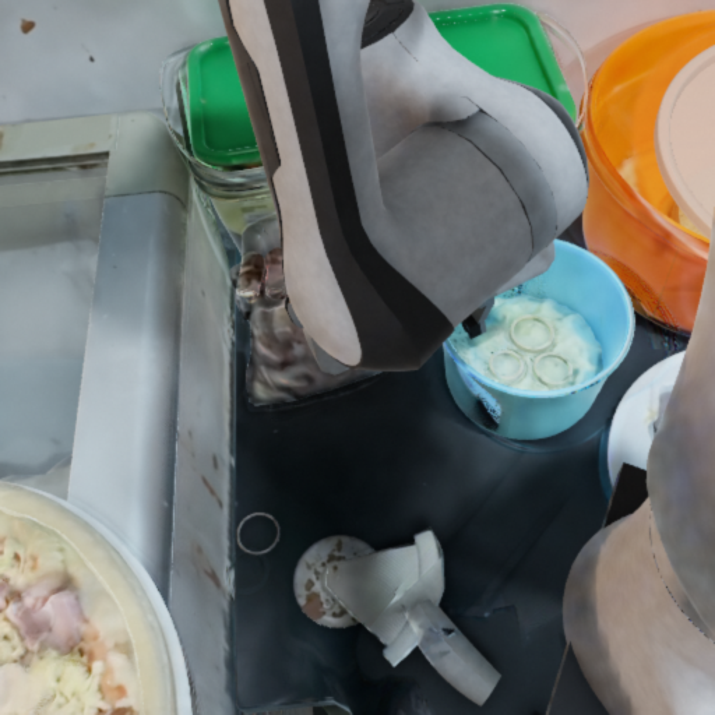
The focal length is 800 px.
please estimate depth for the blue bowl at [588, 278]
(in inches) approx. 28.4 inches
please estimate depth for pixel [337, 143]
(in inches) approx. 12.9 inches
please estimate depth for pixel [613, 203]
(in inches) approx. 28.0 inches
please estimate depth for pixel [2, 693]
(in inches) approx. 17.5 inches
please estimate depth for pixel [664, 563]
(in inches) approx. 13.2 inches
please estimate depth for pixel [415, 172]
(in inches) approx. 15.6 inches
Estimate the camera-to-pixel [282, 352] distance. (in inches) approx. 27.6 inches
